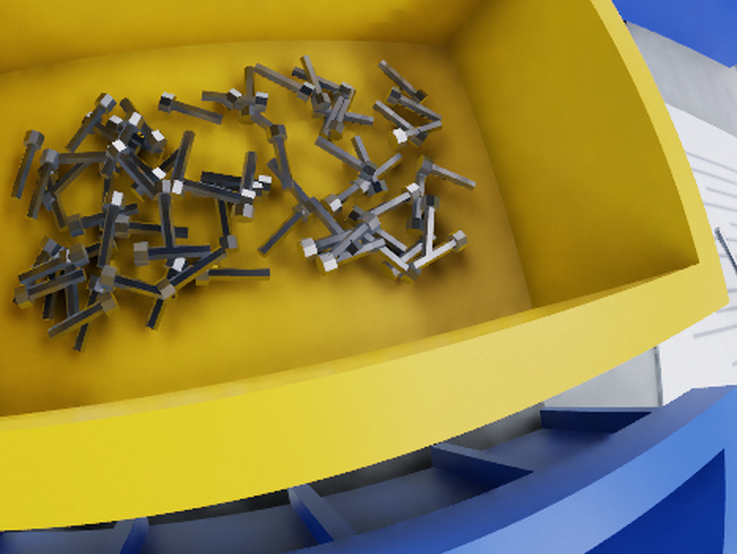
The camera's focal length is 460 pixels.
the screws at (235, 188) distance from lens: 10.5 centimeters
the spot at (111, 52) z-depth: 10.4 centimeters
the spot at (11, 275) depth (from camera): 8.6 centimeters
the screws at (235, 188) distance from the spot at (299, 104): 3.4 centimeters
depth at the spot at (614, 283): 10.3 centimeters
